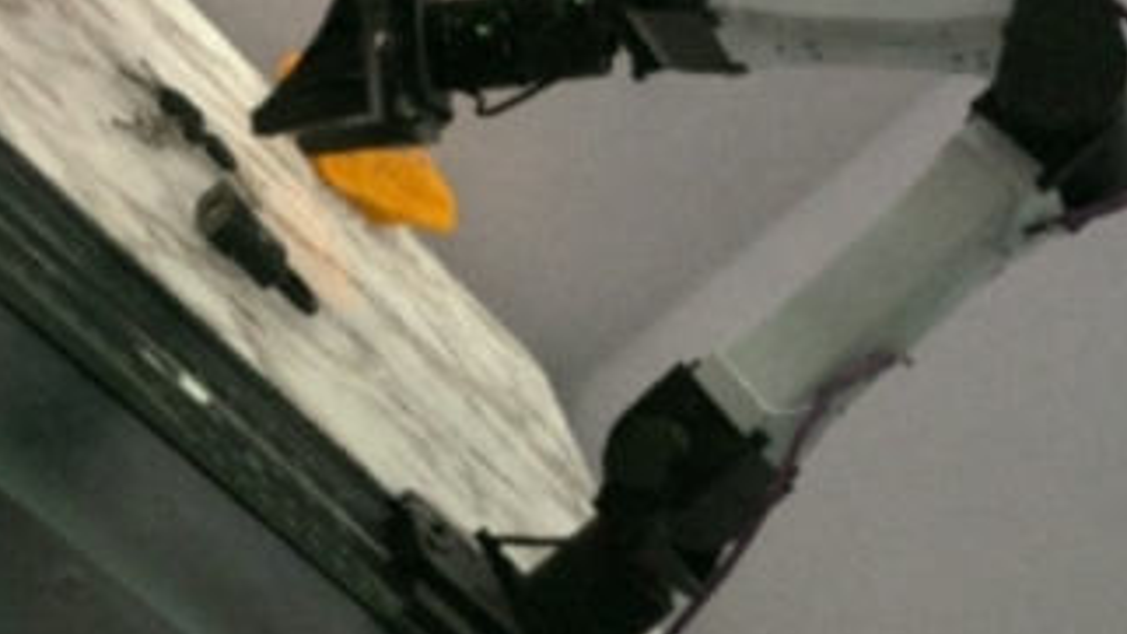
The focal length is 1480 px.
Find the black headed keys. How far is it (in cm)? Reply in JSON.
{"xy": [187, 124], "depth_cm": 94.6}
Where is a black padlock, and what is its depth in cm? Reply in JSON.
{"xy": [250, 250], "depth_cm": 81.9}
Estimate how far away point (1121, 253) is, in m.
1.180
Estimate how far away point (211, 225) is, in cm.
81.2
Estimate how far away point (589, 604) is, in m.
0.710
